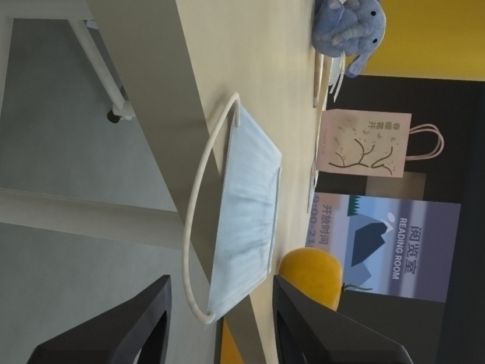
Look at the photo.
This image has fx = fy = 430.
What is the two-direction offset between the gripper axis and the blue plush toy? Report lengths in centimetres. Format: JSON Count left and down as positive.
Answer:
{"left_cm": -14.2, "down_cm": -7.3}
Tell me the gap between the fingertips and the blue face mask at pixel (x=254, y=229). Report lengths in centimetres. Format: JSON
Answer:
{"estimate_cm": 7.5}
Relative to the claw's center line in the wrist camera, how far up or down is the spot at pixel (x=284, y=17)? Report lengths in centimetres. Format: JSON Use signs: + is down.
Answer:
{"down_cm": -9.8}
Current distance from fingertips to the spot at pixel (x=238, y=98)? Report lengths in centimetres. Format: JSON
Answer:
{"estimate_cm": 7.5}
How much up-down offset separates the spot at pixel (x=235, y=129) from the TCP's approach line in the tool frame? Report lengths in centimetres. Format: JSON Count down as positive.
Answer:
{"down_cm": -6.0}
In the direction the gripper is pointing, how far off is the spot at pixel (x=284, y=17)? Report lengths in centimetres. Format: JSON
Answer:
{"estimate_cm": 16.4}
